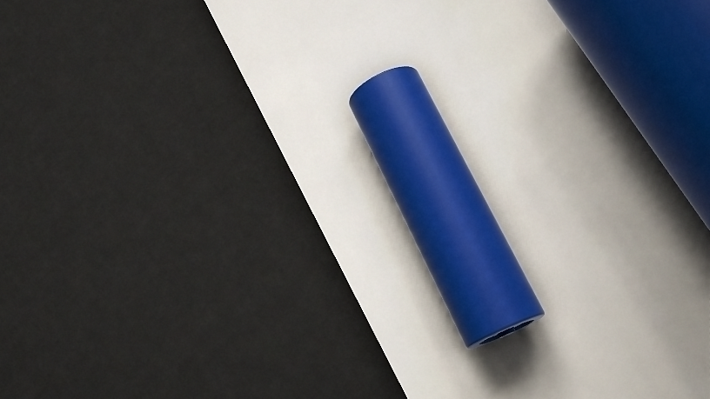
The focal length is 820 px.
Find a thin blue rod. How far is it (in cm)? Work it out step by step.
Location: (457, 266)
Endpoints: (377, 74), (508, 334)
Size in pixels = √((508 − 377)² + (334 − 74)²) = 291 px
True size ≈ 5.0 cm
Depth = focal length × true size / size in pixels = 820 × 5.0 / 291 = 14.1 cm
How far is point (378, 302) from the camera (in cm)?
15.0
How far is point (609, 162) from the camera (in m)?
0.146
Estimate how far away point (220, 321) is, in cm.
16.4
